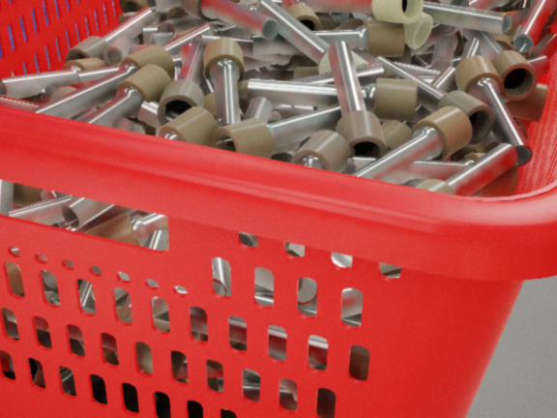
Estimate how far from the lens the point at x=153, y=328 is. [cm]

40.1

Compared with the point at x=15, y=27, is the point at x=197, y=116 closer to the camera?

yes

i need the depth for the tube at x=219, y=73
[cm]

56.1

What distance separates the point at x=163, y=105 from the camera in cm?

52.3

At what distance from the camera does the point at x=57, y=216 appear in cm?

49.9

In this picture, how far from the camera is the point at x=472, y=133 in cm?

54.2

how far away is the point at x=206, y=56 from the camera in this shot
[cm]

57.7

